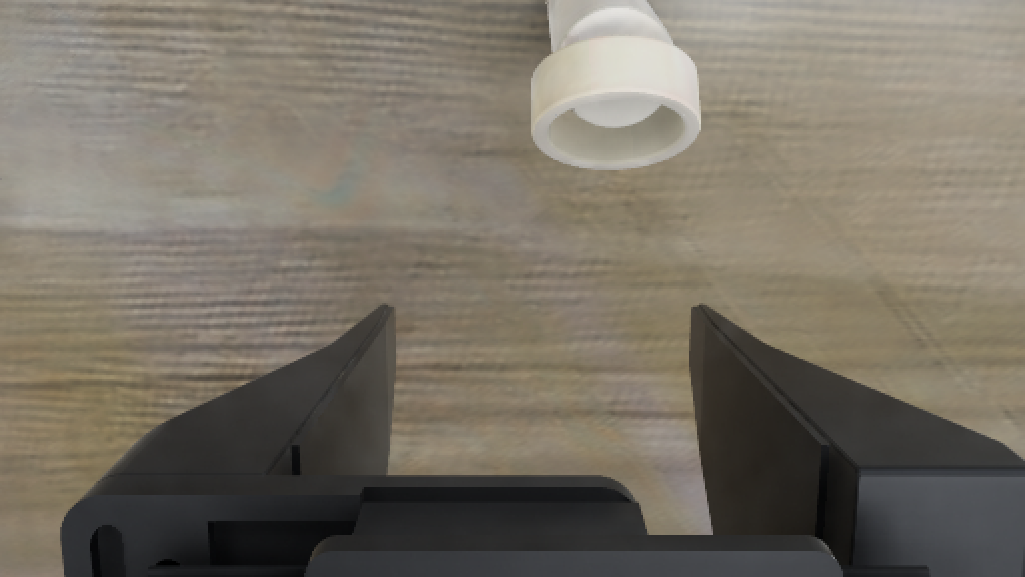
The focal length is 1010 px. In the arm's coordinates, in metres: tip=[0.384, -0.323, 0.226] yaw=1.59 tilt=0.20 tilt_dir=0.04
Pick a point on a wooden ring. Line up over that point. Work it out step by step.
Wooden ring: pixel (563, 71)
Where the gripper would land: (527, 116)
Offset right in the image ≈ 0.006 m
Offset up in the image ≈ 0.037 m
Image right, in the arm's axes = (cos(yaw), sin(yaw)) = (cos(1.59), sin(1.59)) = (-0.019, 1.000)
Image up, in the arm's axes = (-sin(yaw), cos(yaw)) = (-1.000, -0.019)
Move = offset right * image right + offset up * image up = 0.006 * (-0.019, 1.000) + 0.037 * (-1.000, -0.019) = (-0.037, 0.005) m
Goal = tip + move = (0.384, -0.323) + (-0.037, 0.005) = (0.347, -0.318) m
Length of the move = sqrt((-0.037)^2 + 0.005^2) = 0.037 m
Lined up to begin with (within 0.02 m)? 0.037 >= 0.02, so no
